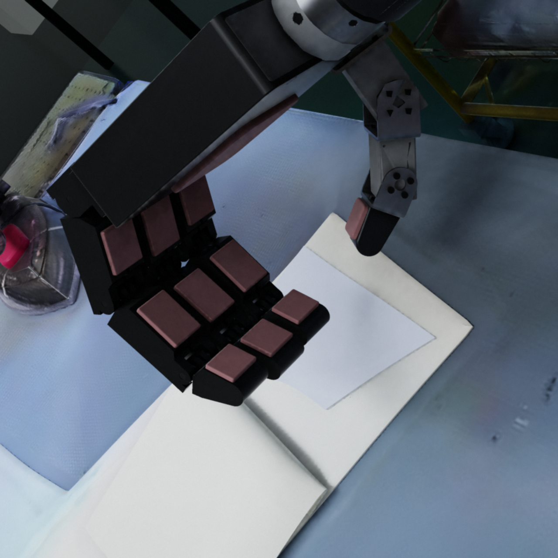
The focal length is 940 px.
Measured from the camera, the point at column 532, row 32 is 140.9 cm away.
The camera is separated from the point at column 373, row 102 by 49.3 cm.
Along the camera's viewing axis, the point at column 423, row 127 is 204.8 cm out.
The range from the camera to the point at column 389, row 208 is 51.2 cm.
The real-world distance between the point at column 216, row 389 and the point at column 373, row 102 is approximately 17.2 cm.
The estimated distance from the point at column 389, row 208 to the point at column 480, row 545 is 18.1 cm.
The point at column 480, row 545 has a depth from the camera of 44.6 cm.
